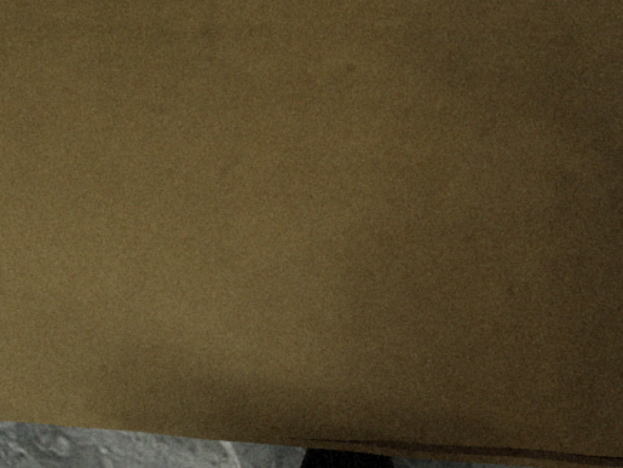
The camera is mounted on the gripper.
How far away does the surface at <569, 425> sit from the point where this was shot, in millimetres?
It's 57 mm away.
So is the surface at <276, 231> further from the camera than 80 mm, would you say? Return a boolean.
False
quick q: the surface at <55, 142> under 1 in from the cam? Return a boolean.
False
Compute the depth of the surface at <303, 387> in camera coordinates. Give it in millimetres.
Estimated at 62 mm.
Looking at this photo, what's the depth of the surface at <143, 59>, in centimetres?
Close to 6.3 cm.
